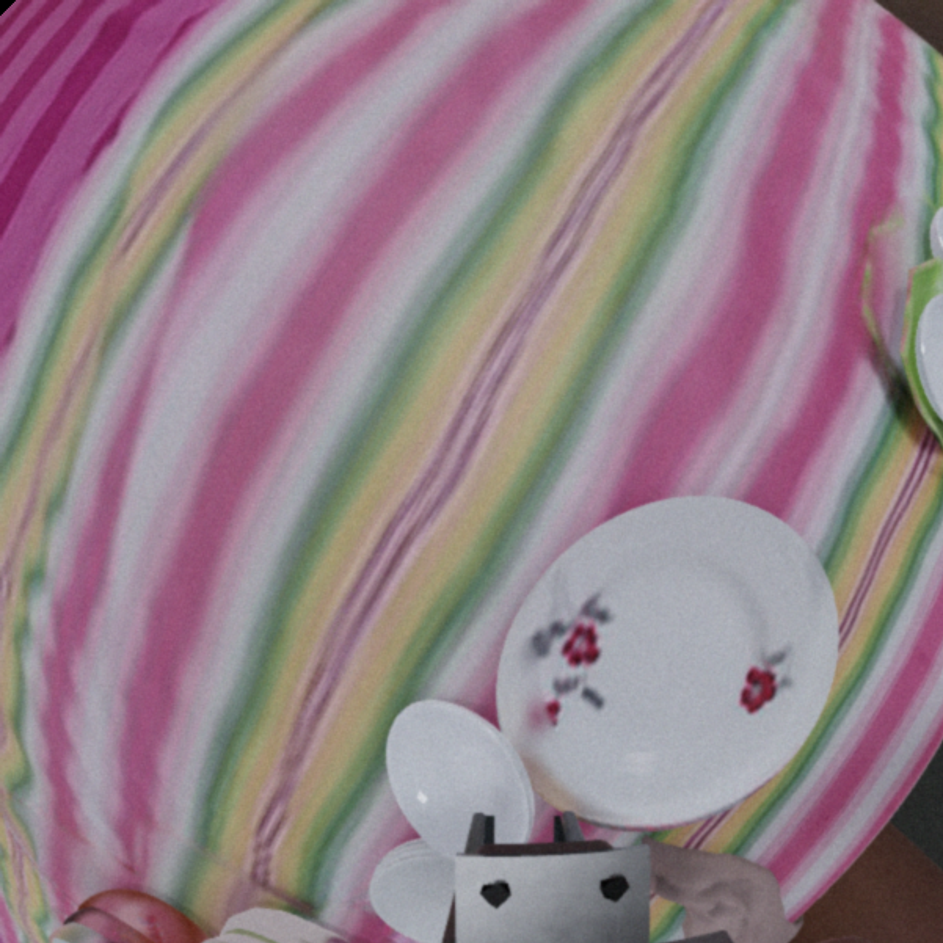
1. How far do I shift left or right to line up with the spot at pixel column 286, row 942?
Left by 12.8 cm.
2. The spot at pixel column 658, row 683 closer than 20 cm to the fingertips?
Yes.
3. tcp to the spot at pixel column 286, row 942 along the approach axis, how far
4.7 cm.
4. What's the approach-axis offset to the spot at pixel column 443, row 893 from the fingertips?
6.3 cm.
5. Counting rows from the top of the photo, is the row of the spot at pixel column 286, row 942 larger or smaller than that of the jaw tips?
Larger.
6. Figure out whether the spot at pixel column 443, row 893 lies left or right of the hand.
Left.
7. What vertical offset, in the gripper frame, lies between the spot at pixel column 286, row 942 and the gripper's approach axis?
Down by 12.9 cm.
